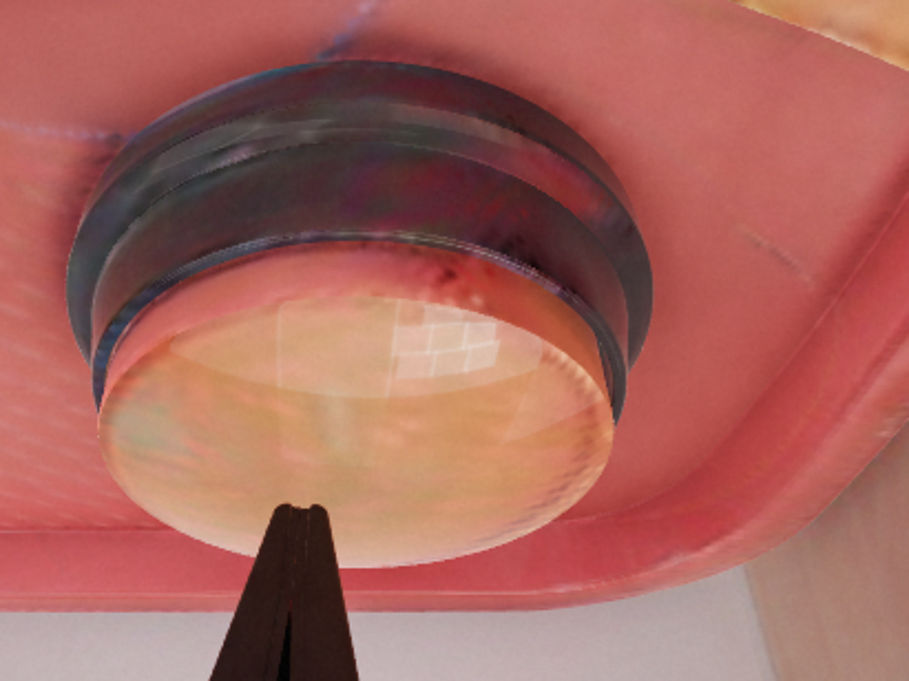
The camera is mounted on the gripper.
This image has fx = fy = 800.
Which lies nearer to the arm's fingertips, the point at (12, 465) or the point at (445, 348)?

My pick is the point at (445, 348).

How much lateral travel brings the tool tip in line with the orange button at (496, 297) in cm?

Something like 2.2 centimeters right.

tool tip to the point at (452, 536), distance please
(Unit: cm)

The point at (452, 536) is 3.1 centimeters away.

